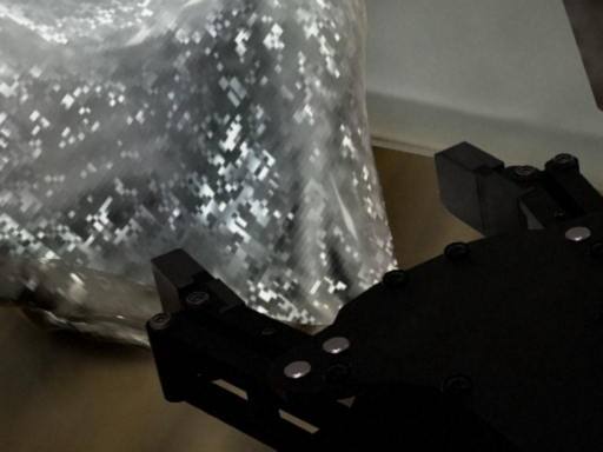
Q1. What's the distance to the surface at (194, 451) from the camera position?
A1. Roughly 41.3 cm

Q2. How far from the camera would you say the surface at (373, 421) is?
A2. Roughly 32.8 cm

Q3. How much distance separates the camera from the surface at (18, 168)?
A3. Roughly 38.2 cm

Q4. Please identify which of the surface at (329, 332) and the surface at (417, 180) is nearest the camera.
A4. The surface at (329, 332)

